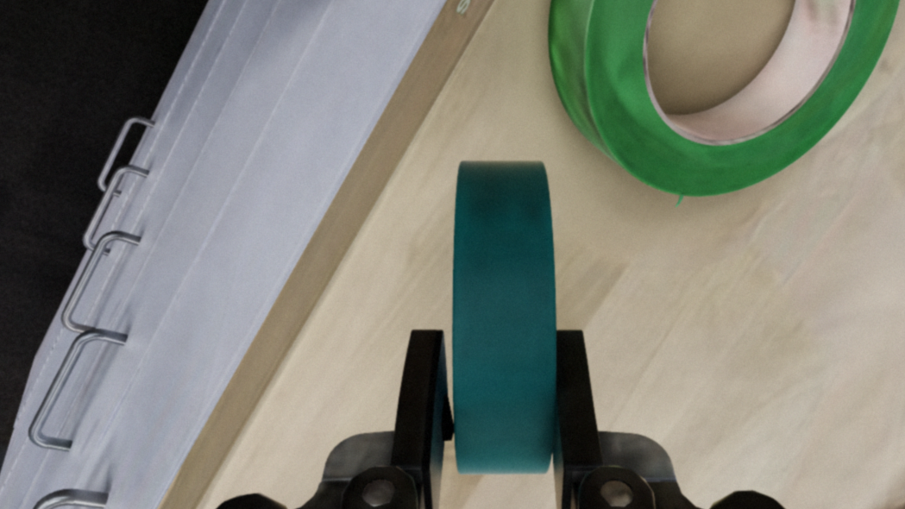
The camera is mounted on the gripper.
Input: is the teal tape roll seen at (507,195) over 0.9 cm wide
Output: yep
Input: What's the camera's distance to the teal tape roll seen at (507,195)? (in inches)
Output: approximately 5.7 in
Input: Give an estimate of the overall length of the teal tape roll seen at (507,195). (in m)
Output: approximately 0.066 m
